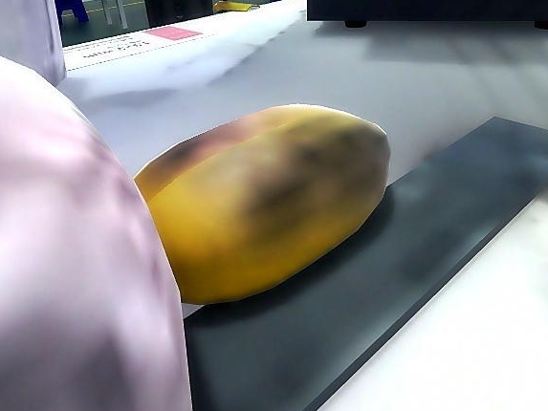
> I'm checking: the dark grey flat slab near (409,249) further than 0.1 metres from the camera?
no
> Report the depth difference of the spot at (42,60) with respect to the spot at (216,304). (in m) Round it.
Around 0.09 metres deeper.
> Say the depth of the spot at (449,258). (in m) Round it.
It's roughly 0.08 metres from the lens.
